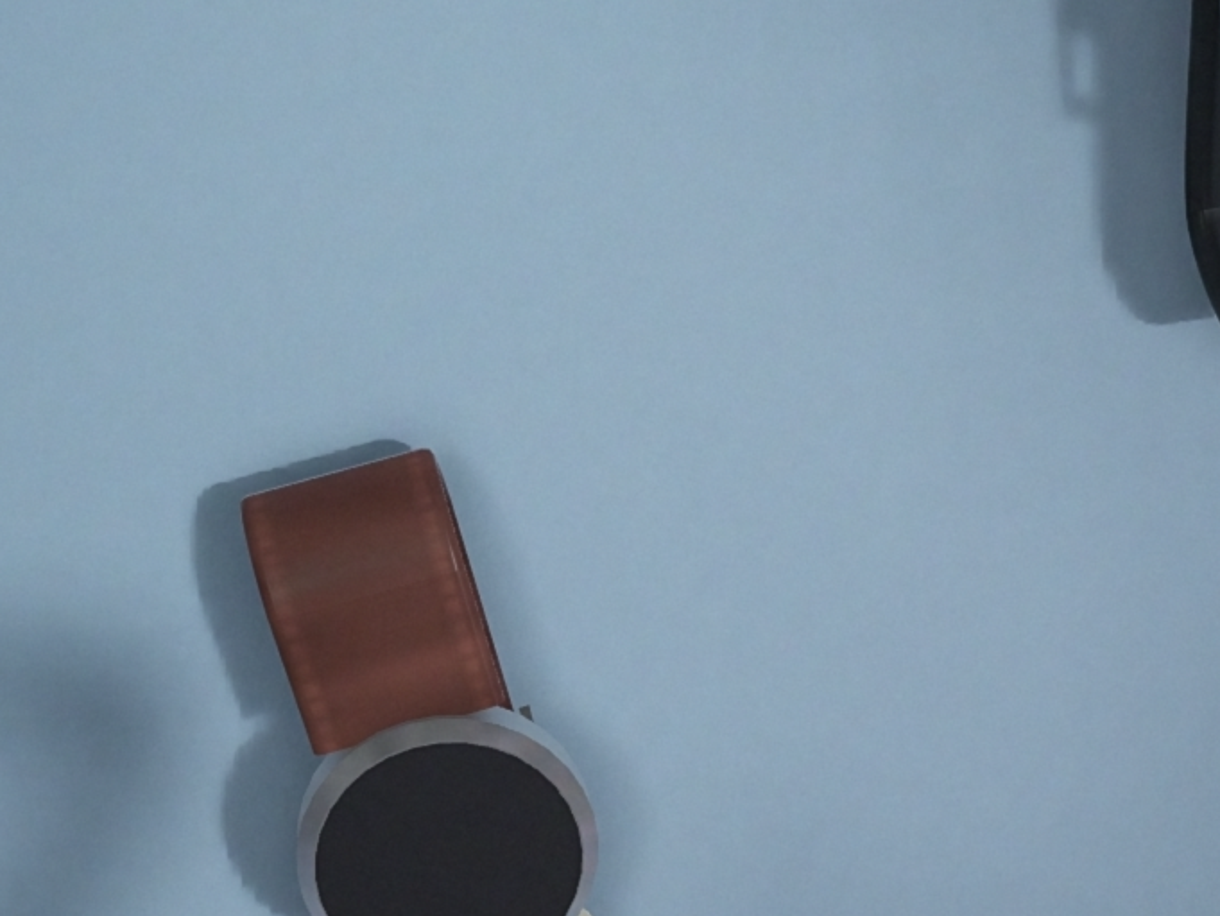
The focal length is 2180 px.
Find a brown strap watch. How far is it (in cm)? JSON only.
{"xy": [500, 852], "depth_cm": 20.1}
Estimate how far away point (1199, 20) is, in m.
0.195
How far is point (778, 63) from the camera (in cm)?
19.6
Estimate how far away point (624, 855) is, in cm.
22.2
